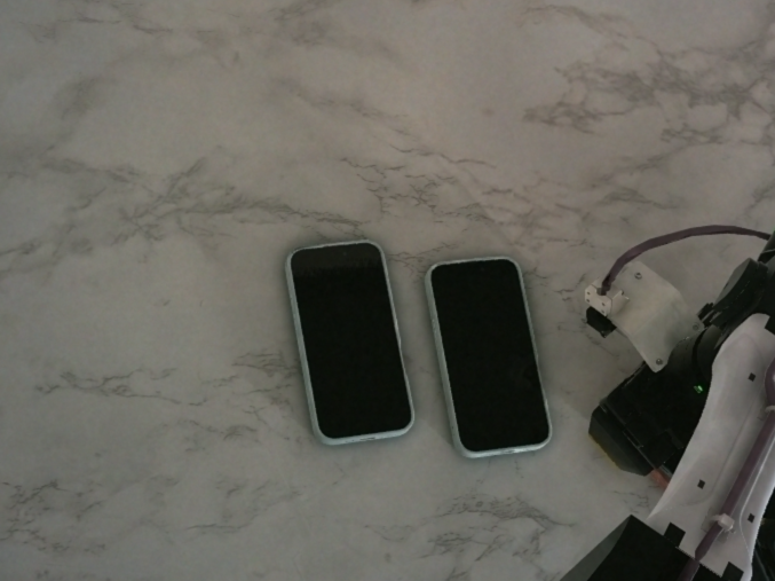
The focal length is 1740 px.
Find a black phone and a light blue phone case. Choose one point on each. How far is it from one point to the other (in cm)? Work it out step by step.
Black phone: pixel (332, 288), depth ≈ 129.2 cm
Light blue phone case: pixel (435, 323), depth ≈ 130.2 cm
Offset in the image plane ≈ 8.1 cm
Depth offset = 130.2 − 129.2 = 1.0 cm
Straight-line distance = √(offset in the image plane² + depth offset²) = √(8.1² + 1.0²) = 8.2 cm
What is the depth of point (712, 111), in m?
1.435
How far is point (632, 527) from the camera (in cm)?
93.4
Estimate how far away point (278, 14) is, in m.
1.373
